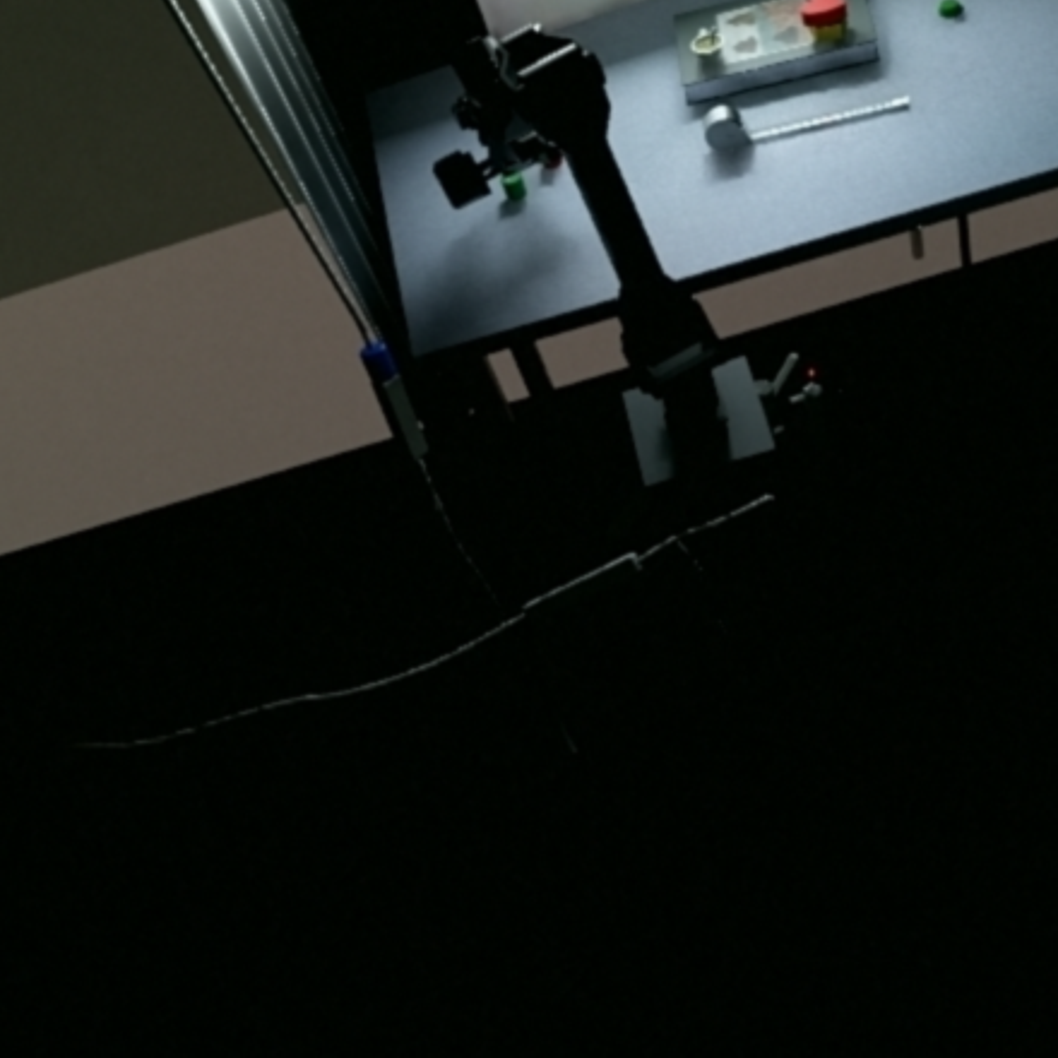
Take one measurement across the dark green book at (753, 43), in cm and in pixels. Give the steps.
Real size ~ 25.1 cm
Edges: (678, 62), (870, 14)
Size in pixels = sqrt((870 - 678)**2 + (62 - 14)**2) = 198 px
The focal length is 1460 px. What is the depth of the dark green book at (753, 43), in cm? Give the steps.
Distance = focal length * real size / size in pixels = 1460 * 25.1 / 198 = 185.1 cm
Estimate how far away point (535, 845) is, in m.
2.128
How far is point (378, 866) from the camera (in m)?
2.173
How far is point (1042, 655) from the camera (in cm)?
210.8
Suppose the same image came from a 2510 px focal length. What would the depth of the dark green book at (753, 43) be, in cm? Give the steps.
Distance = focal length * real size / size in pixels = 2510 * 25.1 / 198 = 318.2 cm
